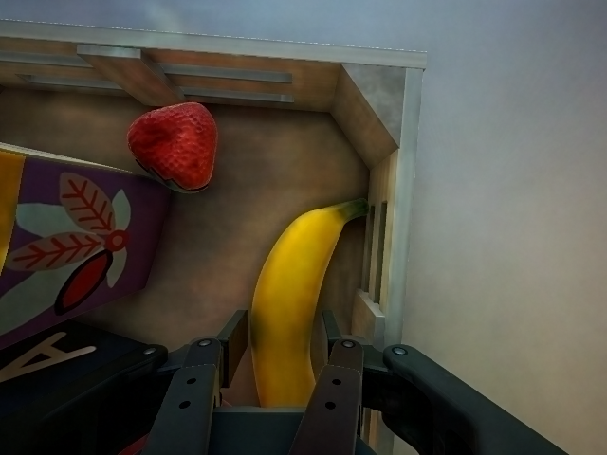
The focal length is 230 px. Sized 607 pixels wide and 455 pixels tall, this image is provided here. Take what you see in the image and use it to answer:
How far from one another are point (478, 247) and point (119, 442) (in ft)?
0.694

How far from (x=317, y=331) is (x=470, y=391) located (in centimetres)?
10.4

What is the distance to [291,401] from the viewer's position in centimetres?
12.2

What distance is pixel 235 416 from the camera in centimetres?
6.1

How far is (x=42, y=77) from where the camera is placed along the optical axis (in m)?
0.150

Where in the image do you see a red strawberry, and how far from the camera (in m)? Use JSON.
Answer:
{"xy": [162, 145], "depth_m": 0.119}

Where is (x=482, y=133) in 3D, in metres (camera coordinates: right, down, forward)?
(0.126, -0.066, 0.163)

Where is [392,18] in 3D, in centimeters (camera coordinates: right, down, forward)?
(6.2, -14.6, 16.2)

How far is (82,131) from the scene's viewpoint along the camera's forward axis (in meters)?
0.159

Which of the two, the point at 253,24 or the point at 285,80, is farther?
the point at 253,24

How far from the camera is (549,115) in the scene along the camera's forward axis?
0.163m

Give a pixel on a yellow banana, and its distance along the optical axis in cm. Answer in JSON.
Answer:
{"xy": [269, 325], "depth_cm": 12.0}

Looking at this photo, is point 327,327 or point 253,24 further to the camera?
point 253,24

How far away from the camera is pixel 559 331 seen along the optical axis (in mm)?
165

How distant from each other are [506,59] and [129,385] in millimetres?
283

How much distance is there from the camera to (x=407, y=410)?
82mm

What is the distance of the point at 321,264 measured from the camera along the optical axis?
125 millimetres

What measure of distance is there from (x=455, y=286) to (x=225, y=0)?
0.850ft

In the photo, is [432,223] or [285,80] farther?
[432,223]
